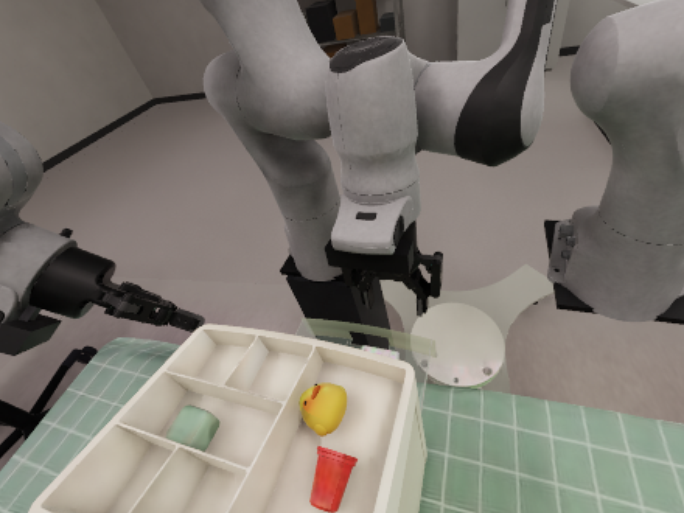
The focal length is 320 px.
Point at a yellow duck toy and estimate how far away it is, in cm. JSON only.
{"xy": [322, 420], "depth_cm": 23.5}
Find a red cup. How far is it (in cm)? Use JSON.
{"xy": [331, 470], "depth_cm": 21.4}
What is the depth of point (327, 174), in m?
0.525
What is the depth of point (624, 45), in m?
0.285
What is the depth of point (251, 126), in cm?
46.4
